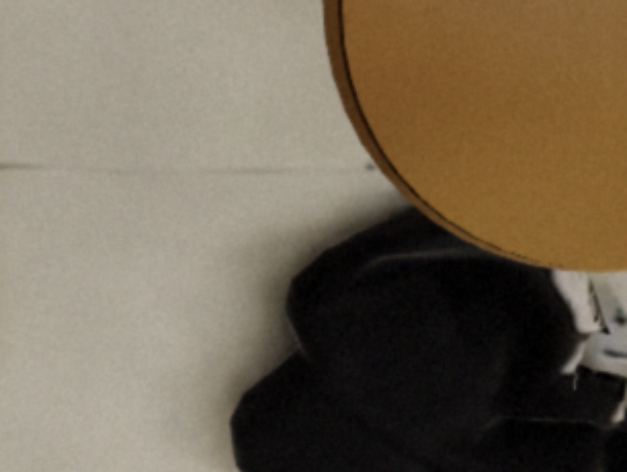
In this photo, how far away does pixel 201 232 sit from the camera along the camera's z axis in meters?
0.284

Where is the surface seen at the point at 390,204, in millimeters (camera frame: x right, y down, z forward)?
(18, -8, 277)

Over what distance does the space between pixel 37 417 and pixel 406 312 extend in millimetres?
109

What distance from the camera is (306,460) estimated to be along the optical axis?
0.298 meters

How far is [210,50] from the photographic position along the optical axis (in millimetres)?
256

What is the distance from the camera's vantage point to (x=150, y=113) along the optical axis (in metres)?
0.266

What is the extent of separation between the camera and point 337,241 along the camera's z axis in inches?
11.17

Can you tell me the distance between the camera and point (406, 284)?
0.278 meters

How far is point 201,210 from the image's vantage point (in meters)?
0.281

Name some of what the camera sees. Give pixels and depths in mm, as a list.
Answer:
- black rag [400, 440]: 293 mm

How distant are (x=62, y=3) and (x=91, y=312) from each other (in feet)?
0.276

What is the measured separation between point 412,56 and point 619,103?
1.06 inches

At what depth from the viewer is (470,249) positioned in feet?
0.890

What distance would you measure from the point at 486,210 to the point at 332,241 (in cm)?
13.2

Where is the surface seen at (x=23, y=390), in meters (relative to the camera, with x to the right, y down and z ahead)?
(-0.075, 0.040, 0.316)
